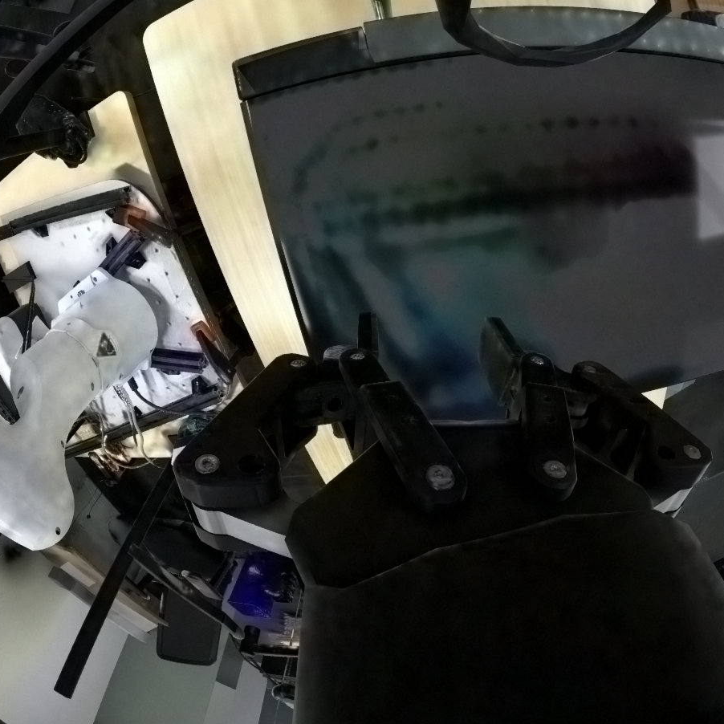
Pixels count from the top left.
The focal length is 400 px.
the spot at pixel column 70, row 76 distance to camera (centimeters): 100.4
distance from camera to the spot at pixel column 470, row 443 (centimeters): 9.3
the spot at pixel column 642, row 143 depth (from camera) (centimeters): 17.8
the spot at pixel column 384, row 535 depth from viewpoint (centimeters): 7.0
